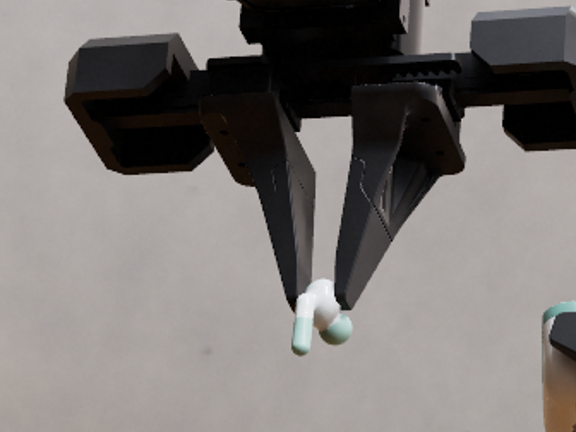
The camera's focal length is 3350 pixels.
Question: The earbud located at (309, 311) nearer to the lens than the spot at pixel (465, 232)? True or false?
Answer: true

Question: How far is the spot at pixel (69, 179) from where the picture was taken, in centimetres? Reply in plain English.
Answer: 185 centimeters or so.

Question: Is the spot at pixel (468, 225) located more distant from the camera compared to the spot at pixel (287, 264)? True or false?
Answer: true

Question: How far is the spot at pixel (462, 388) from the earbud located at (309, 311), in centimetres? Reply in plain English.
Answer: approx 88 centimeters

Question: 310 centimeters — is the spot at pixel (462, 388) closer than that to the camera? True or false?
Answer: true

Question: distance from camera to the spot at pixel (6, 326), in centimetres? Reply in plain English.
Answer: 183 centimeters, roughly.

Question: i need the depth for the spot at pixel (504, 429)
Give it in centimetres. Reply in plain English.
Answer: It's about 203 centimeters away.

